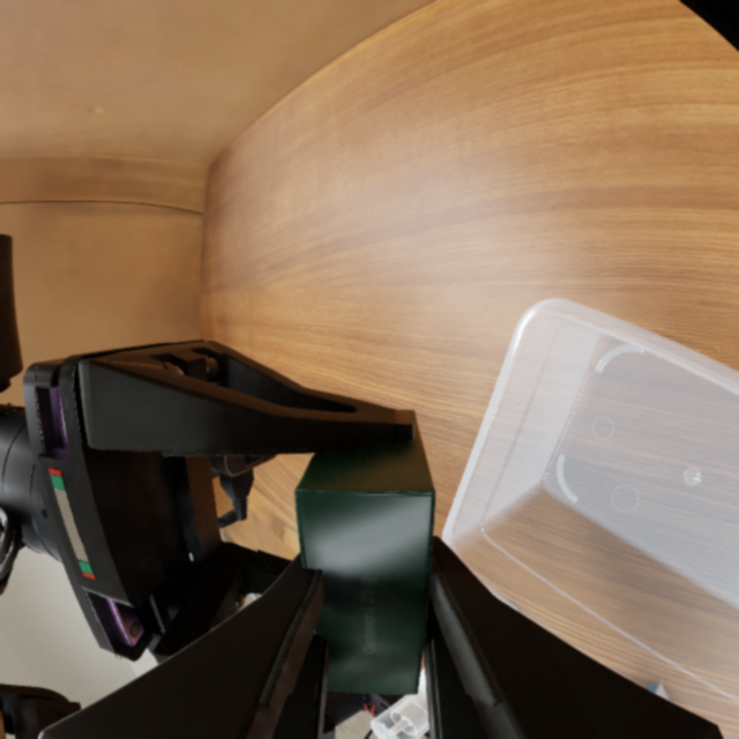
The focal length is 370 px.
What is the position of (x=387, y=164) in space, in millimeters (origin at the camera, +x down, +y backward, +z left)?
(-179, -293, -16)

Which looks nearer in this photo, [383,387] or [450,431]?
[450,431]

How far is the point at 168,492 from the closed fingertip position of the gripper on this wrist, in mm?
76

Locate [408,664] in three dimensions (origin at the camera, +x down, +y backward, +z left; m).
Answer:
(0.070, -0.069, -0.009)

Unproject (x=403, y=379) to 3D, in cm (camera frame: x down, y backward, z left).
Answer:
(0.8, -30.6, -2.8)

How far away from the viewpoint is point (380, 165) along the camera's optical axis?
30.0 cm

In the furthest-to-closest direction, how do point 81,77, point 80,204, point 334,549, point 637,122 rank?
point 80,204
point 81,77
point 637,122
point 334,549

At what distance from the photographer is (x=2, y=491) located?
77mm

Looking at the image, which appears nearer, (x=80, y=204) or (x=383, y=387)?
(x=383, y=387)

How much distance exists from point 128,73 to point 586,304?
536 millimetres

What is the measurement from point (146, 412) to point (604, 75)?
0.932ft

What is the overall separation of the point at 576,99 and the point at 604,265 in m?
0.11

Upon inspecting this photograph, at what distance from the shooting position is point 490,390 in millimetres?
247

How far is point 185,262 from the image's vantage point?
0.66 metres

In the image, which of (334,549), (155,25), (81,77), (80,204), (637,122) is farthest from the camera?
(80,204)

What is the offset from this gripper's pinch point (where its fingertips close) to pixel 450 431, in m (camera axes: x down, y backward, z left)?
(-0.001, -0.186, -0.059)

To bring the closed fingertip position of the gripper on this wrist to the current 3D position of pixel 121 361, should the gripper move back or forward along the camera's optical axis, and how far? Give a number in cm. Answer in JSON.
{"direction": "back", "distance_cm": 1.7}

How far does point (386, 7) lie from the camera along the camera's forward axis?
23.5cm

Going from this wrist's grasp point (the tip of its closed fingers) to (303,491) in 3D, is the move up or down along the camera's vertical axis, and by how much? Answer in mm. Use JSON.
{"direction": "up", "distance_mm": 26}

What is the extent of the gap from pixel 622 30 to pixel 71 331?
0.82 m

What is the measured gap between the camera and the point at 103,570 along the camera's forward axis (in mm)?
71

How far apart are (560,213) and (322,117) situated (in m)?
0.30

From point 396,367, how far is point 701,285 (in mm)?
234

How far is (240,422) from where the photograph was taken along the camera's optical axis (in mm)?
76

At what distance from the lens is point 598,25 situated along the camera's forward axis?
5.39 inches

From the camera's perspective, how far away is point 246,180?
0.51 meters

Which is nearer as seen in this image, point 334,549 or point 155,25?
point 334,549
